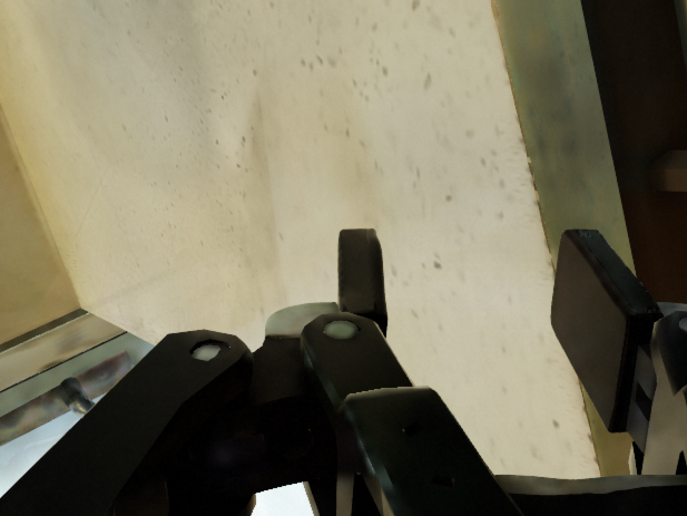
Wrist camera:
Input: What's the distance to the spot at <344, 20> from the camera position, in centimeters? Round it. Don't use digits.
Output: thirty centimetres
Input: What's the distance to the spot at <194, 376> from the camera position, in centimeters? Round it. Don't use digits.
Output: eleven centimetres
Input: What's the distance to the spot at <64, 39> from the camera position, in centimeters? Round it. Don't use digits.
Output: fifty-five centimetres
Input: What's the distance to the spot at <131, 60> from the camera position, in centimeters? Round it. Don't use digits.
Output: forty-seven centimetres
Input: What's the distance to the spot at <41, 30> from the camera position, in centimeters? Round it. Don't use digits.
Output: fifty-eight centimetres
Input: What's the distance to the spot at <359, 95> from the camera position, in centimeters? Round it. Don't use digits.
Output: thirty-one centimetres
